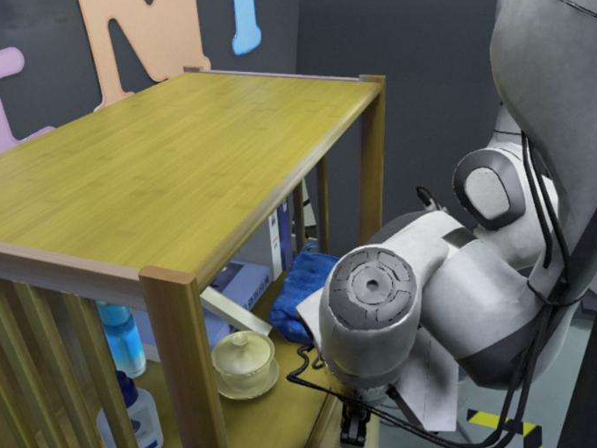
The camera's distance to the cream crockery located at column 230, row 355 comes out to 74 centimeters.
The straight-line distance between the cream crockery located at column 230, row 355 and the surface at column 441, row 403 is 34 centimeters.
The photo places the cream tea cup located at column 248, row 378 at a depth of 74 centimeters.
